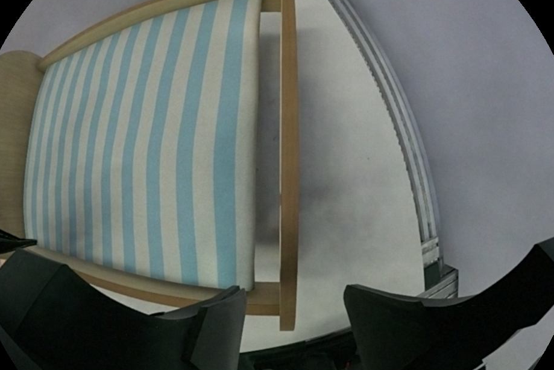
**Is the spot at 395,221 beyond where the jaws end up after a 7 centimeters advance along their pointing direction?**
Yes

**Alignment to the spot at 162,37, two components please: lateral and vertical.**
15.5 centimeters left; 18.5 centimeters up

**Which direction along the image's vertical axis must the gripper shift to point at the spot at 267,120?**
Up

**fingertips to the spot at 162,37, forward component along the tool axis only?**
18.5 centimeters

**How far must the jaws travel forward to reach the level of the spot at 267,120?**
22.7 centimeters

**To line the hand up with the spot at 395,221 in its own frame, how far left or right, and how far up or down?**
17.1 centimeters right; 7.2 centimeters down

